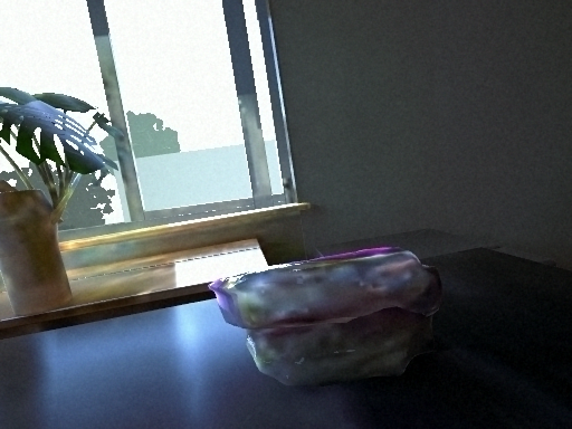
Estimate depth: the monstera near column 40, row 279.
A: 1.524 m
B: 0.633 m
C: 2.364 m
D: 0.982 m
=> B
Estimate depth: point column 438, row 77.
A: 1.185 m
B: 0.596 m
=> A
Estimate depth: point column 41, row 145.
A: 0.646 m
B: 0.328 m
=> A
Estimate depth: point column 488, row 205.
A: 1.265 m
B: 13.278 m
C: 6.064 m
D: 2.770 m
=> A
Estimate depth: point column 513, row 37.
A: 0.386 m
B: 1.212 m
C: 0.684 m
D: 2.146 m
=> B
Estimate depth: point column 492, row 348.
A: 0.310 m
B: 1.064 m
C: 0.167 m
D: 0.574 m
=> A
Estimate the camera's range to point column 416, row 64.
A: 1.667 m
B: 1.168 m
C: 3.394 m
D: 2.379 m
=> B
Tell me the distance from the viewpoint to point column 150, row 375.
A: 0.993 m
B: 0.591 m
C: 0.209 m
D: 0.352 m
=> D
